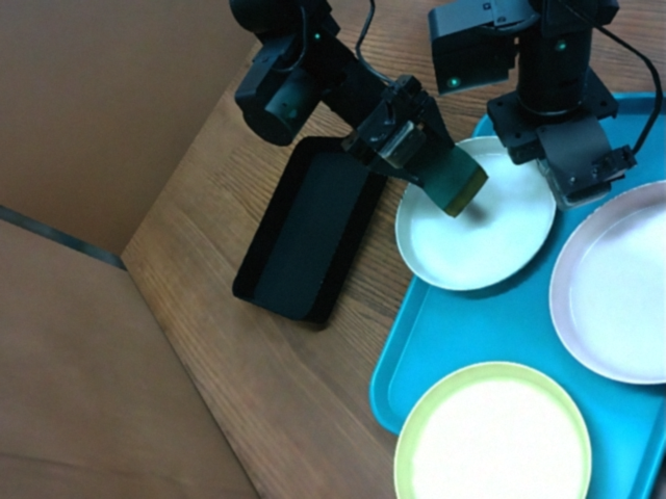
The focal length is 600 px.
Checking: how far is the black tray at [321, 233] from pixel [289, 113]?
31.5 cm

Compute the depth of the black tray at [321, 233] in camera coordinates.
86.3 cm

pixel [289, 113] further than 40 cm from cam
Return a boolean.
true

Can you tell how far pixel [234, 40] is from the camera?
124.2 cm

What is the distance between the camera and pixel [159, 87]?
120.1 cm

What's the spatial distance between pixel [159, 87] and pixel [273, 207]?
46.1 cm

Pixel [10, 21] vs pixel [398, 219]: is the first one nearer the camera? Return a boolean.
false

